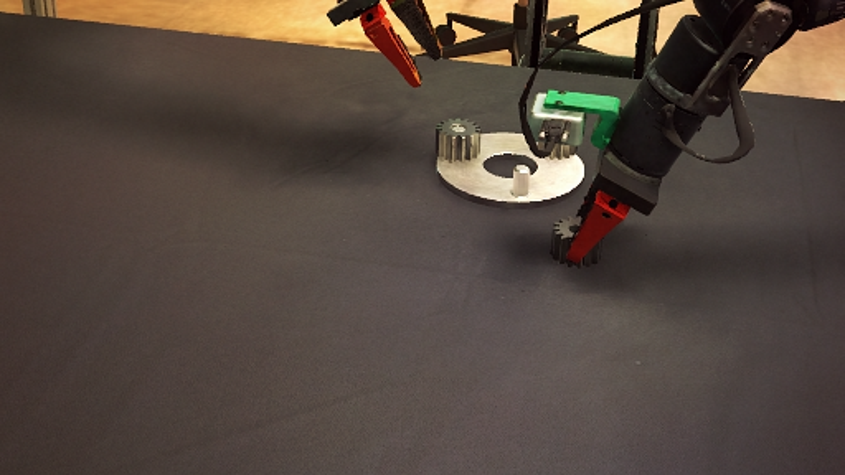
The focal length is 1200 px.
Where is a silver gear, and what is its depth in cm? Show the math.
Position in the image: (471, 150)
Edge pixels: (435, 140), (480, 140)
Apparent size = 480 − 435 = 45 px
True size ≈ 4.1 cm
Distance = focal length × true size / apparent size = 1200 × 4.1 / 45 = 109.3 cm
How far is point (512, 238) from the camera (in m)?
1.021
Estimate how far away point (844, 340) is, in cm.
90.5
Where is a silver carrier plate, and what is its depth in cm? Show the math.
Position in the image: (522, 195)
Edge pixels: (435, 171), (583, 171)
Apparent size = 583 − 435 = 148 px
True size ≈ 13.7 cm
Distance = focal length × true size / apparent size = 1200 × 13.7 / 148 = 111.1 cm
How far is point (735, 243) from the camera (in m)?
1.023
